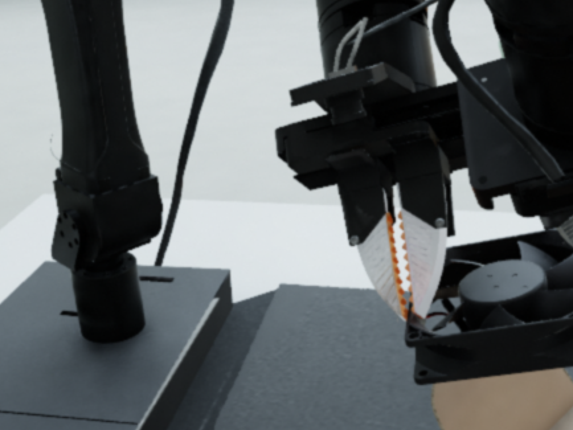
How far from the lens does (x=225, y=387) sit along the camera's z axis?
774 mm

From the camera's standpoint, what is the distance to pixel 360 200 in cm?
41.7

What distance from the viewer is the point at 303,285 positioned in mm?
945

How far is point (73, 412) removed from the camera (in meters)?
0.671

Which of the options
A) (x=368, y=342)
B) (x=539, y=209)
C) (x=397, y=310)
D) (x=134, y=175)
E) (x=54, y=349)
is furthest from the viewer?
(x=368, y=342)

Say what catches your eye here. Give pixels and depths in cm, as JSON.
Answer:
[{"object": "cooling fan", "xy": [510, 299], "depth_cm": 38.9}]

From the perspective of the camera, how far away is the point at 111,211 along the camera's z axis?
696 mm

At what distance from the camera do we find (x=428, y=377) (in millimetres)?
387

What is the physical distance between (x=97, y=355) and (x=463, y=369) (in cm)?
45.1

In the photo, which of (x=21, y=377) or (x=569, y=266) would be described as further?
(x=21, y=377)

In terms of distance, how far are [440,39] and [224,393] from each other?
544 mm

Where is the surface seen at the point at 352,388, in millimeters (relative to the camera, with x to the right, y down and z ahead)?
(61, 159, 756)

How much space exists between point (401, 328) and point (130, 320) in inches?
10.83

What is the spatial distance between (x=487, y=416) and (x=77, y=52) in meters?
0.402

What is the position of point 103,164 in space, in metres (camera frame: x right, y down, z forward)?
(-0.148, -0.040, 0.683)

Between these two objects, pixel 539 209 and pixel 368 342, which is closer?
pixel 539 209

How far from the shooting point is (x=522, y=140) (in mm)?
268

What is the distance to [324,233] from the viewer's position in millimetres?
1101
